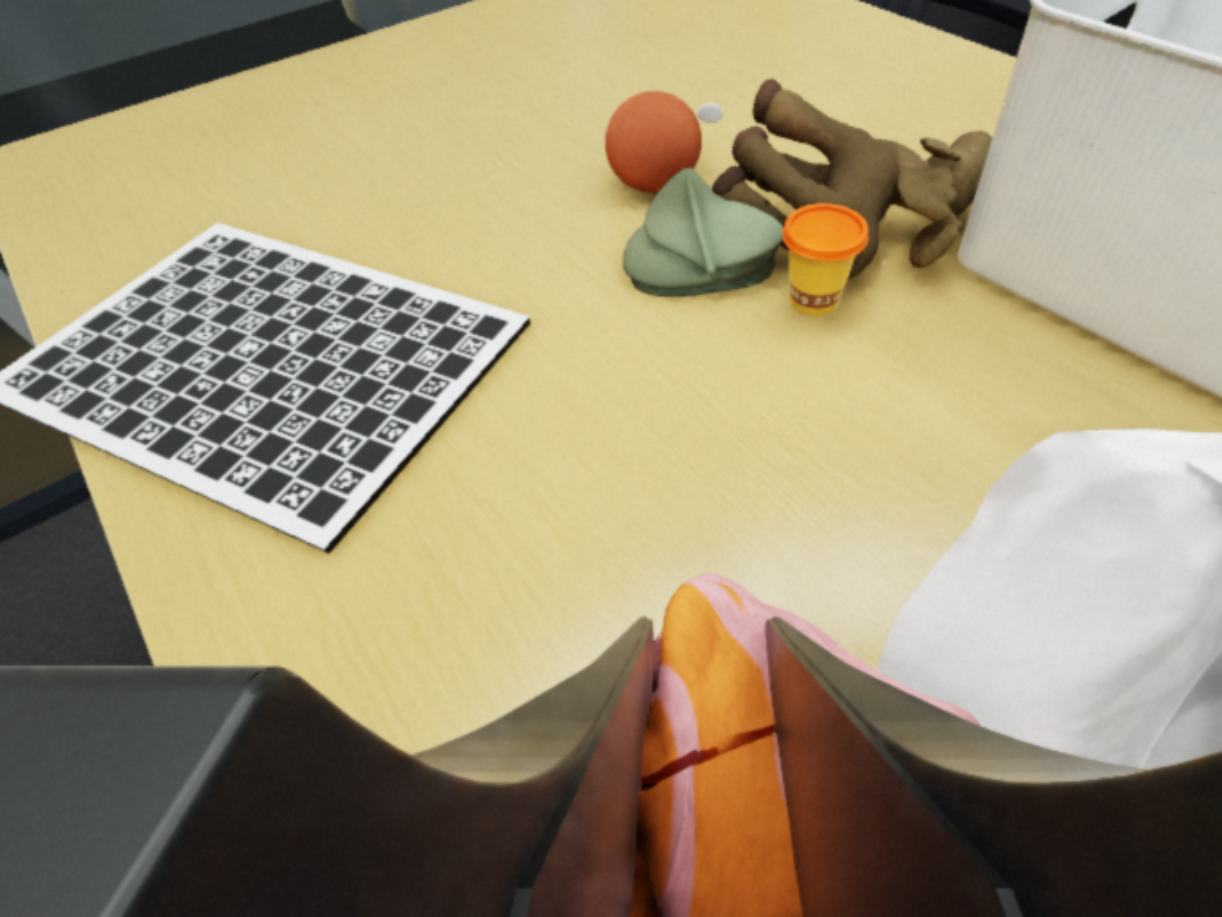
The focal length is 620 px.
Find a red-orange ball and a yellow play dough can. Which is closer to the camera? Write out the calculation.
Red-orange ball: at (658, 129), depth ≈ 49.2 cm
Yellow play dough can: at (827, 288), depth ≈ 42.7 cm
Depths: 42.7 < 49.2
Closer to the camera: yellow play dough can
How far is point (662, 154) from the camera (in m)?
0.499
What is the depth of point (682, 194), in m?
0.457
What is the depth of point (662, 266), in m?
0.460
